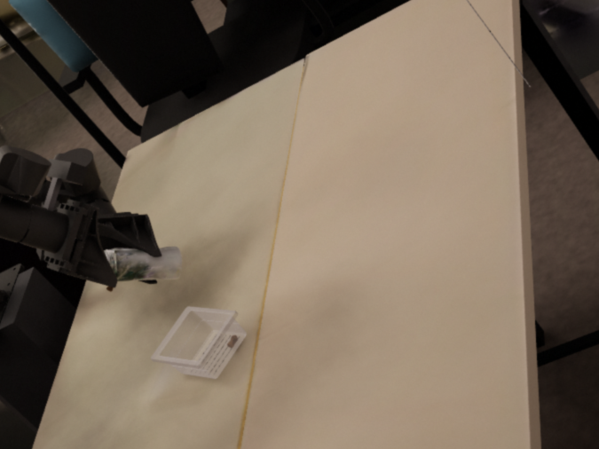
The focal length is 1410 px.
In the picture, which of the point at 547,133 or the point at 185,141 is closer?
the point at 185,141

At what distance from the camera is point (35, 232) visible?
191.2 cm

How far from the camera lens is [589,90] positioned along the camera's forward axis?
3.31m

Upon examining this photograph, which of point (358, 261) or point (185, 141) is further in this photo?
point (185, 141)

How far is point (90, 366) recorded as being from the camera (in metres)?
2.17

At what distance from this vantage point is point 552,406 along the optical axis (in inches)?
104.56

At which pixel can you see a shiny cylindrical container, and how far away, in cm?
(169, 264), 208.3 cm

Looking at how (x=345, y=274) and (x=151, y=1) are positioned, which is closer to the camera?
(x=345, y=274)

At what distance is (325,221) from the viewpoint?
2.06m

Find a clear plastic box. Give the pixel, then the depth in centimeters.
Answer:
[203,349], 200.8 centimeters

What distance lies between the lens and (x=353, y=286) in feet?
6.23

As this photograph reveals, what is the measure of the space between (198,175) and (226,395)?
1.995ft

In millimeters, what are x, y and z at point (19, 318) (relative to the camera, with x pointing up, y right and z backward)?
(-156, -468, -2344)

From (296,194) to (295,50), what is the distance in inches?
44.94

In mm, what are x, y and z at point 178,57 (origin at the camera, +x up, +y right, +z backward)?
(370, -267, -3110)

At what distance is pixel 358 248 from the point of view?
1956 mm

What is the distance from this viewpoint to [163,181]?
2474 mm

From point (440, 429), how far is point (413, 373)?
0.379ft

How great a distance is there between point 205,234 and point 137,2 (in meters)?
0.93
